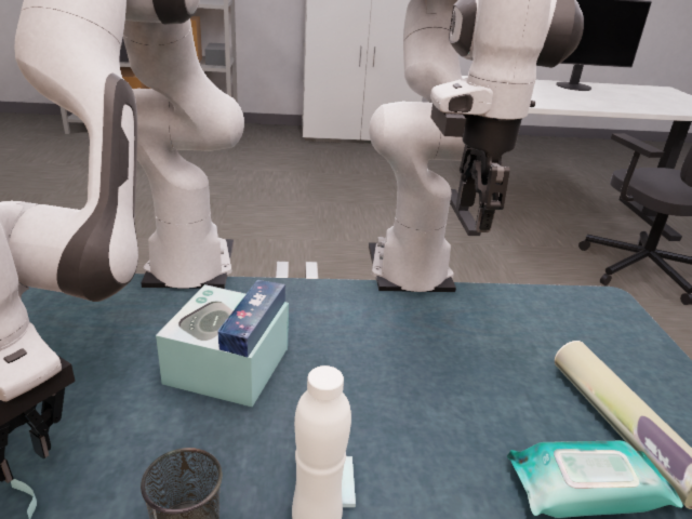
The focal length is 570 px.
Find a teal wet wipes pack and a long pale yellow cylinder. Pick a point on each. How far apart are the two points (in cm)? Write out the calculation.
Teal wet wipes pack: pixel (633, 480), depth ≈ 75.8 cm
Long pale yellow cylinder: pixel (608, 393), depth ≈ 91.0 cm
Gap in the image plane ≈ 8.9 cm
Depth gap = 91.0 − 75.8 = 15.2 cm
Straight-line distance = √(gap in the image plane² + depth gap²) = √(8.9² + 15.2²) = 17.6 cm
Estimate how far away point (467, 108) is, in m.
0.742
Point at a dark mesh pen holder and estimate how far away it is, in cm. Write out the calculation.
Pixel: (193, 507)
Edge pixels: (140, 483), (221, 483)
Size in the image = 221 − 140 = 81 px
True size ≈ 9.2 cm
Distance = focal length × true size / size in the image = 570 × 9.2 / 81 = 64.7 cm
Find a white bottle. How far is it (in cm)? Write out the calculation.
Pixel: (328, 454)
Edge pixels: (295, 454), (345, 456)
Size in the image = √((345 − 295)² + (456 − 454)²) = 50 px
True size ≈ 6.0 cm
Distance = focal length × true size / size in the image = 570 × 6.0 / 50 = 68.4 cm
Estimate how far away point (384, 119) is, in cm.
107.1
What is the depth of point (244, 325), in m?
0.864
